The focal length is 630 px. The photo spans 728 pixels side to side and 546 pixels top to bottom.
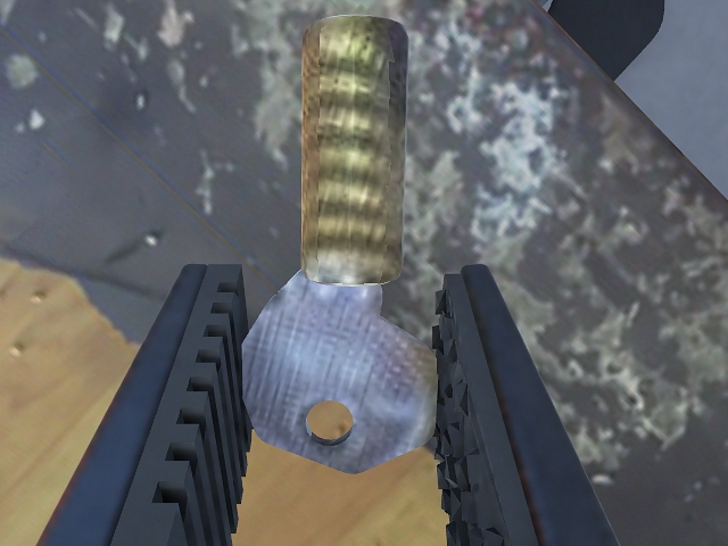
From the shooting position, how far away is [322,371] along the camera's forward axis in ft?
0.250

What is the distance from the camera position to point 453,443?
65 millimetres

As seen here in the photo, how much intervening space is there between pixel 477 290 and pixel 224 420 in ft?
0.103

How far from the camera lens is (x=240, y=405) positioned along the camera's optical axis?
0.077 metres

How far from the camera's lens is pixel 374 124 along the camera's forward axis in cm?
6.7

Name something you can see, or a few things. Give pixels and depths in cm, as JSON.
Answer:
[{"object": "silver key", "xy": [325, 300], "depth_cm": 7.5}]

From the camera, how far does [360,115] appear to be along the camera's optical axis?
6.7 centimetres

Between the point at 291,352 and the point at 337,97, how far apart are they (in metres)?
0.030

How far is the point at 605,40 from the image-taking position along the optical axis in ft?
3.270

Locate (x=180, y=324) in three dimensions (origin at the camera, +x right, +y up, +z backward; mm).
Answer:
(-19, -5, -65)

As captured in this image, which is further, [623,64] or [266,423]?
[623,64]

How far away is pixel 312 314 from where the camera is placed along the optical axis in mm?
75

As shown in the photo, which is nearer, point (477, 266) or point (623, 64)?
point (477, 266)

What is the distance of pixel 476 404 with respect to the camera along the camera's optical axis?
58 mm

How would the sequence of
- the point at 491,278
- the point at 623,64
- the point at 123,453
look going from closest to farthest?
the point at 123,453 → the point at 491,278 → the point at 623,64

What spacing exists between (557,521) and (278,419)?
0.129 ft

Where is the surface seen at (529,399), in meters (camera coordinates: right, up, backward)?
(0.015, -0.011, -0.057)
